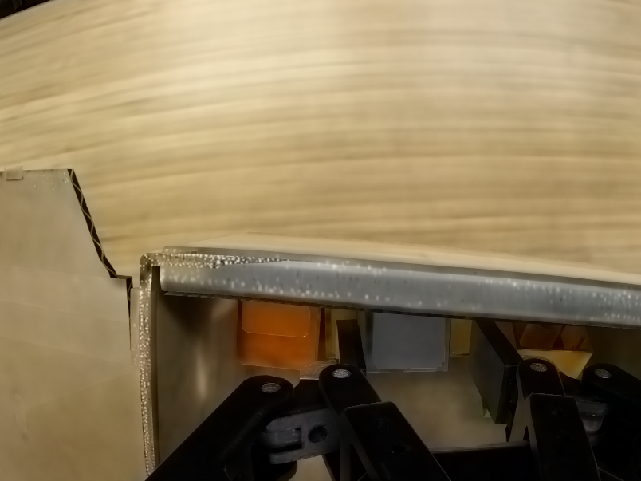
which farther the surface at (x=548, y=281) vs the surface at (x=512, y=222): surface at (x=512, y=222)
which farther the surface at (x=144, y=364) vs the surface at (x=481, y=135): surface at (x=481, y=135)
which farther the surface at (x=144, y=325) vs the surface at (x=155, y=243): surface at (x=155, y=243)
